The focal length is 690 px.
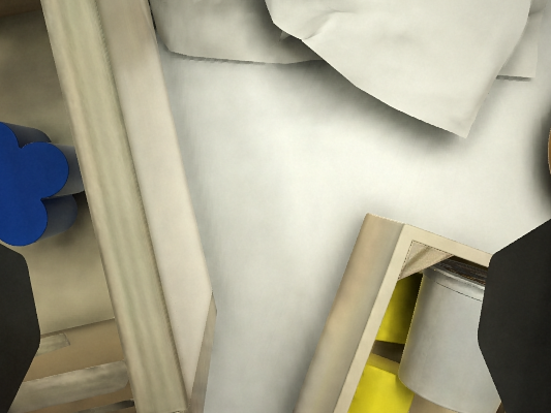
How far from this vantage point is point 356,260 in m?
0.268

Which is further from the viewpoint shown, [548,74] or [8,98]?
[548,74]

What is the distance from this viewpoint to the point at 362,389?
0.823 feet

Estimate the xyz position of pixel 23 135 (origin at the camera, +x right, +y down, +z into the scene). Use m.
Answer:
(-0.083, -0.023, 0.226)

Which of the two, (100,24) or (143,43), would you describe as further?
(143,43)

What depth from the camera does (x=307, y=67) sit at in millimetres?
277

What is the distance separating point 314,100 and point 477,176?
0.074 m

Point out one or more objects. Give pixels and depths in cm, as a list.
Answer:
- blue clover block (12,158): 21.8 cm

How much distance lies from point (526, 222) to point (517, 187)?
1.5cm

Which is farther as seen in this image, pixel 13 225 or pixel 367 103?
pixel 367 103

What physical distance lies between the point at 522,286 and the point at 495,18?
0.712 feet

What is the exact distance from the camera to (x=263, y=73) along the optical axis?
0.276m

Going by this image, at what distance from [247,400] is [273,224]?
0.073 metres

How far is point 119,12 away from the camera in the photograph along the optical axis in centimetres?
16.8

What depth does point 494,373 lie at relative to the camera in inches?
2.84

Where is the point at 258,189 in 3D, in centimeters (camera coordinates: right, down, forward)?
(-0.7, -0.7, 27.8)

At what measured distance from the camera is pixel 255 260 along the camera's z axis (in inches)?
11.01

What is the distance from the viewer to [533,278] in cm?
6.1
